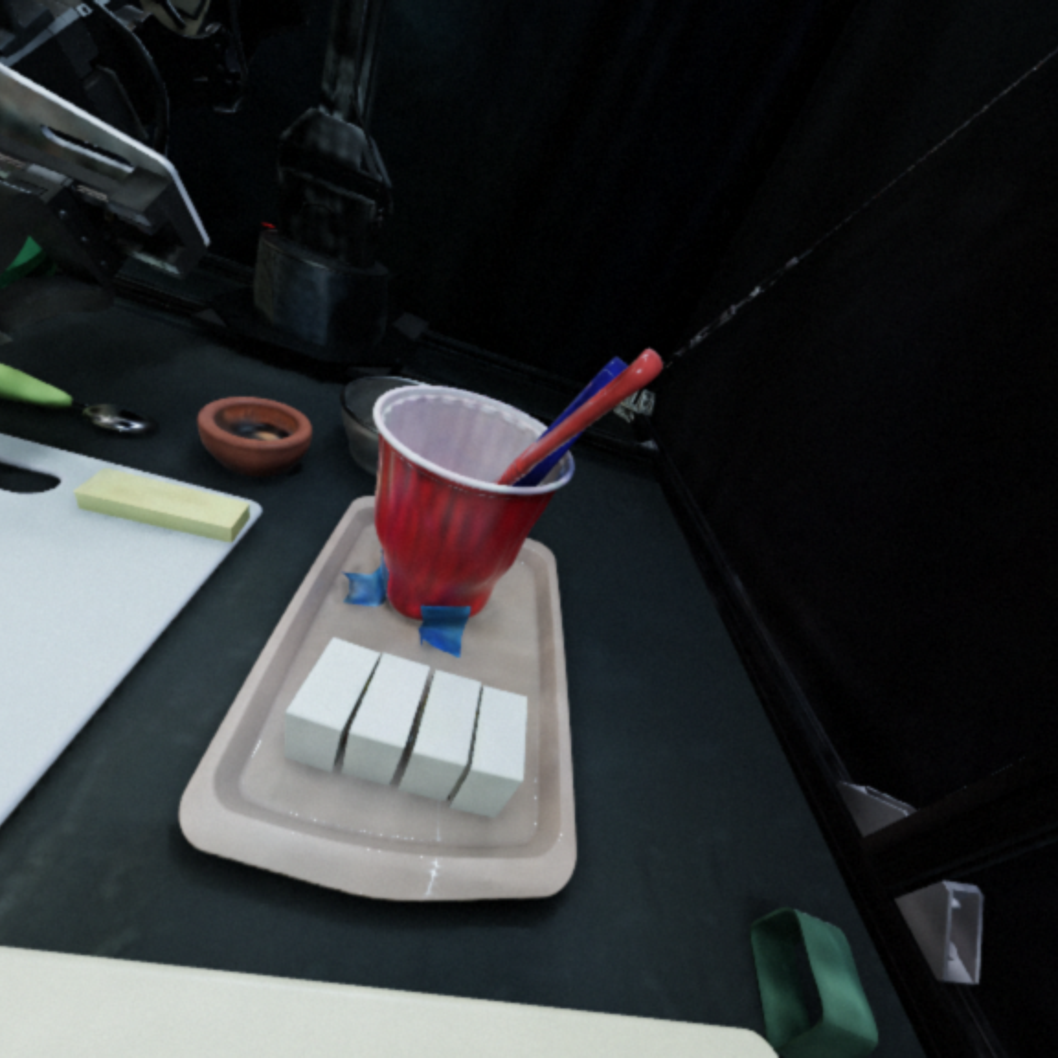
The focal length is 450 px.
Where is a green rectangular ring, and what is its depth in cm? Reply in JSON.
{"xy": [842, 996], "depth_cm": 15.7}
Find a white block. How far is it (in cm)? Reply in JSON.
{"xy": [371, 755], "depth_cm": 17.3}
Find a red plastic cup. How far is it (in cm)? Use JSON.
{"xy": [452, 540], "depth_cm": 20.4}
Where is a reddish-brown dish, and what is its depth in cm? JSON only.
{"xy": [259, 438], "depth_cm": 32.8}
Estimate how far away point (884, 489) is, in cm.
28.6
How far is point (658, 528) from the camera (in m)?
0.450
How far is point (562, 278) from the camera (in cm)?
60.1
